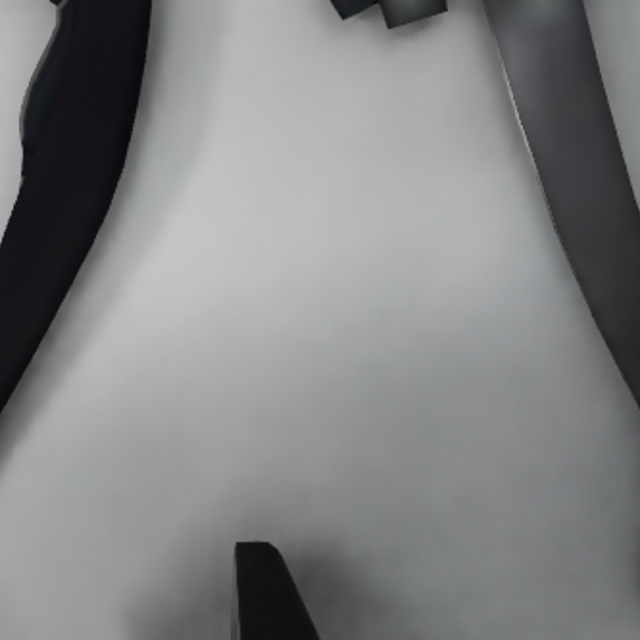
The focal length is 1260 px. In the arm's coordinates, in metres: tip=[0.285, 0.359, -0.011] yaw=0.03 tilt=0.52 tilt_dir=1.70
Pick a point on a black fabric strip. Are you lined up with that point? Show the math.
Black fabric strip: pixel (37, 273)
Spot straight below the gripper: (97, 523)
Offset right in the picture ≈ -0.004 m
Offset up in the picture ≈ 0.025 m
Picture right, in the arm's axes = (cos(yaw), sin(yaw)) = (cos(0.03), sin(0.03)) = (1.000, 0.030)
Picture up, in the arm's axes = (-sin(yaw), cos(yaw)) = (-0.030, 1.000)
Move = offset right × picture right + offset up × picture up = -0.004 × (1.000, 0.030) + 0.025 × (-0.030, 1.000) = (-0.005, 0.025) m
Goal = tip + move = (0.285, 0.359) + (-0.005, 0.025) = (0.280, 0.384) m
Length of the move = √((-0.005)² + 0.025²) = 0.025 m
Lined up (within 0.02 m)? 0.025 ≥ 0.02, so no
